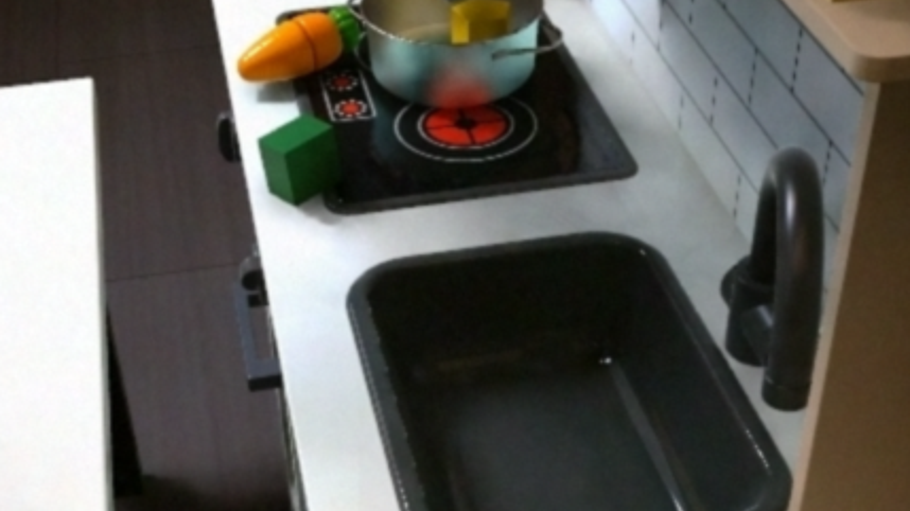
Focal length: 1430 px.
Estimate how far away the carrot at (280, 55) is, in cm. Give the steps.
Real span: about 5.0 cm
Endpoints: (240, 76), (307, 42)
Apparent span = sqrt((307 - 240)^2 + (76 - 42)^2) = 75 px
Distance from the camera = focal length * real span / apparent span = 1430 * 5.0 / 75 = 95.3 cm
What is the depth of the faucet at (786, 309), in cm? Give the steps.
Real span: about 11.5 cm
Endpoints: (786, 146), (786, 411)
Apparent span = 411 - 146 = 265 px
Distance from the camera = focal length * real span / apparent span = 1430 * 11.5 / 265 = 62.1 cm
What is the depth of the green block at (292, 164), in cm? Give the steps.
Real span: about 4.7 cm
Endpoints: (265, 178), (335, 143)
Apparent span = sqrt((335 - 265)^2 + (178 - 143)^2) = 78 px
Distance from the camera = focal length * real span / apparent span = 1430 * 4.7 / 78 = 86.2 cm
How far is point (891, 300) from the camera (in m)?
0.543
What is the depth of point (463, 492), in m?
0.748
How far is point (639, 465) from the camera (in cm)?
76.1
